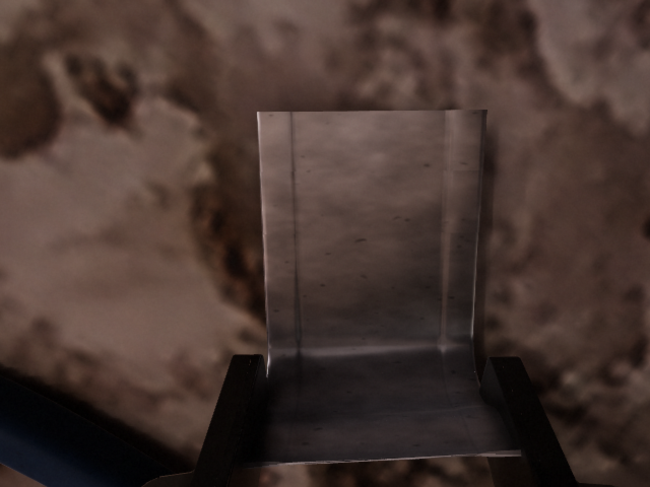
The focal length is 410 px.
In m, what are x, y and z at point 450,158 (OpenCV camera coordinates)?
(0.030, -0.020, 0.096)

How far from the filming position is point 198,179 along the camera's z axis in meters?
0.11

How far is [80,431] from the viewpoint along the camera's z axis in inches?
4.46

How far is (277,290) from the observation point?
0.344 ft

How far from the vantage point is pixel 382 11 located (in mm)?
99

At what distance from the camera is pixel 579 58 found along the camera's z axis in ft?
0.32

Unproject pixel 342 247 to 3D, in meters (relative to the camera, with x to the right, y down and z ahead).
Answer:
(0.005, 0.001, 0.102)

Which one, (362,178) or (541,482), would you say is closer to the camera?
(541,482)

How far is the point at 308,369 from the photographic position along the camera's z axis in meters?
0.11

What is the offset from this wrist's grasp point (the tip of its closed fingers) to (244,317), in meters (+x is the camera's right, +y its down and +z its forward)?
(-0.034, -0.012, 0.013)

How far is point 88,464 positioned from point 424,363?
0.09m

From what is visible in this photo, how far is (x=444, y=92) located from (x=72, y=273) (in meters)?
0.11

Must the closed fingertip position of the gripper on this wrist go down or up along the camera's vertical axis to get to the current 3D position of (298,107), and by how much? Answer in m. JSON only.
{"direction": "up", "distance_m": 0.067}

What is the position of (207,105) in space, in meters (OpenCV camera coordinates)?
(-0.030, -0.035, 0.105)

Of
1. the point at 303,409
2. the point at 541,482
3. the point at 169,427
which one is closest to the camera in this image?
the point at 541,482

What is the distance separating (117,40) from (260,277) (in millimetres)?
69

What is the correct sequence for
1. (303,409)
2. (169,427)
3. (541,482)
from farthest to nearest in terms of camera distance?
1. (169,427)
2. (303,409)
3. (541,482)

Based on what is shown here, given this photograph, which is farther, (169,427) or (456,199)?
(169,427)

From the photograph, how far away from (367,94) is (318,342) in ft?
0.21

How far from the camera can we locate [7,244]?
0.378 ft

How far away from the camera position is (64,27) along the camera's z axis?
4.11 inches

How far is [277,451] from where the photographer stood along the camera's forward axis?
8.2cm

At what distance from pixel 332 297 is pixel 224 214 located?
36 mm

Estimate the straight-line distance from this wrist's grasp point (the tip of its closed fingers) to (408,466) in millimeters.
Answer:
41

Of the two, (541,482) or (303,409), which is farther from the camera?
(303,409)

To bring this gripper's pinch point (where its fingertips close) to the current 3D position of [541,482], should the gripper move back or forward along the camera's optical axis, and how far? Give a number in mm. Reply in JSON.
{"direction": "back", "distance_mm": 35}

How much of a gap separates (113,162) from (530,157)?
0.355 feet
